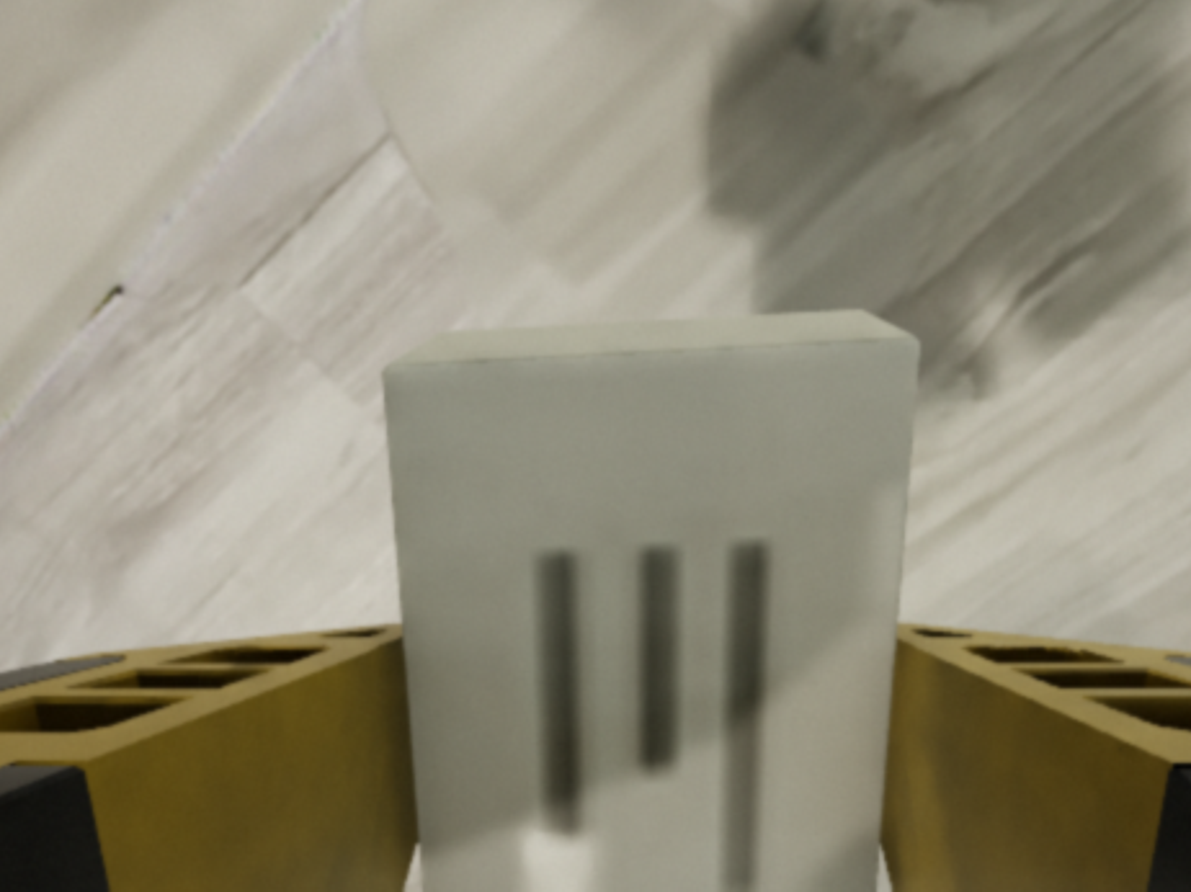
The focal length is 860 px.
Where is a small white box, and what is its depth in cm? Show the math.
Position in the image: (712, 705)
Edge pixels: (399, 600), (899, 600)
Span in pixels = 899 - 399 = 500 px
True span: about 5.0 cm
Distance = focal length * true span / span in pixels = 860 * 5.0 / 500 = 8.6 cm
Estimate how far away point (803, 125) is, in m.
0.318
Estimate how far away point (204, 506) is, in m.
0.357
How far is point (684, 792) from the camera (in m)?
0.092
